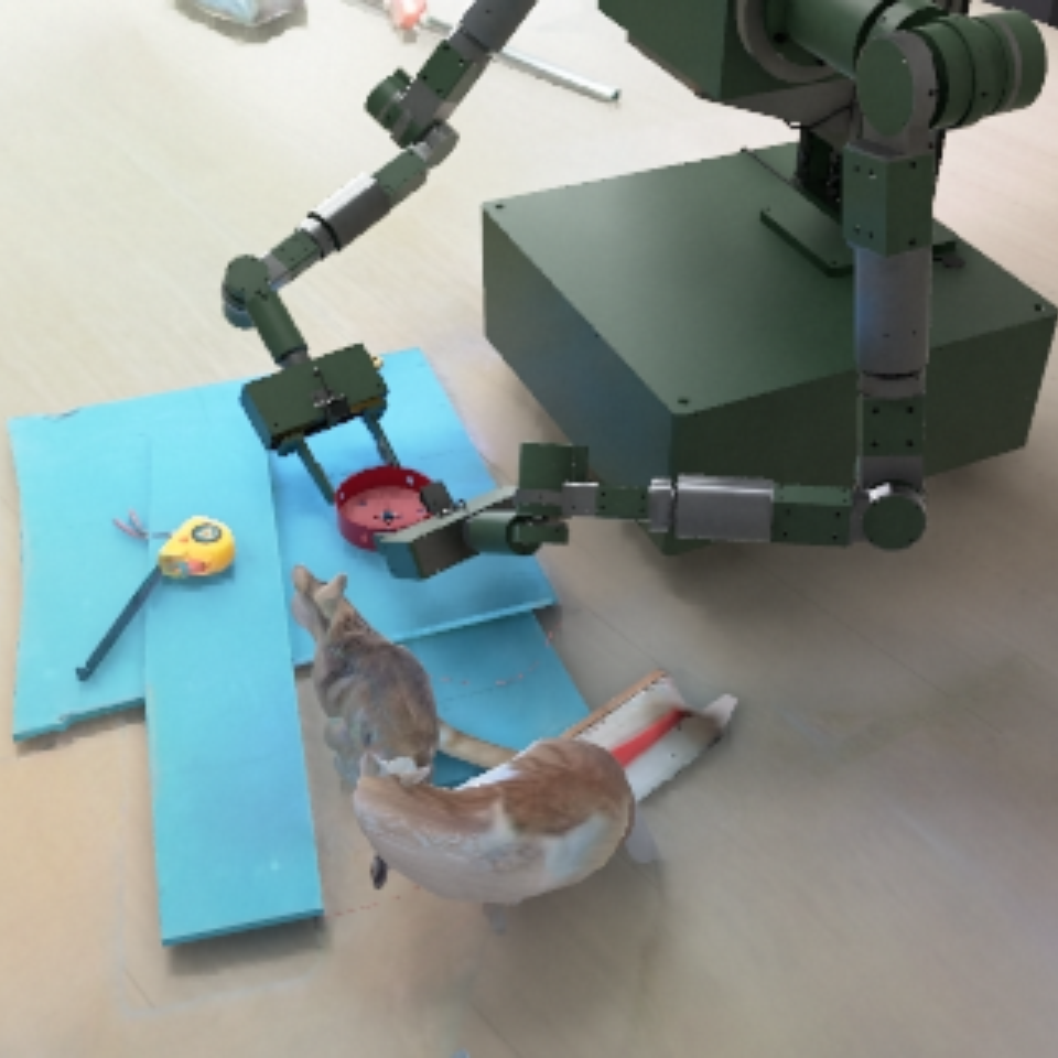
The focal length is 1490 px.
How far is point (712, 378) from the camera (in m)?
1.57
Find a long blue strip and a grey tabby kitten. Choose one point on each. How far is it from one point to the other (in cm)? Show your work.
Long blue strip: pixel (256, 838), depth ≈ 133.8 cm
Grey tabby kitten: pixel (355, 659), depth ≈ 140.2 cm
Difference across the image ≈ 17.3 cm
Depth difference = 140.2 - 133.8 = 6.4 cm
Distance = √(difference across the image² + depth difference²) = √(17.3² + 6.4²) = 18.4 cm
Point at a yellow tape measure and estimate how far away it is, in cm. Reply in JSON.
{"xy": [206, 547], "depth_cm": 159.4}
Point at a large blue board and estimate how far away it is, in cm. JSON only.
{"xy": [67, 537], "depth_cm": 166.4}
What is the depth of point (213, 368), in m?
1.97
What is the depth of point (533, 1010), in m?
1.25
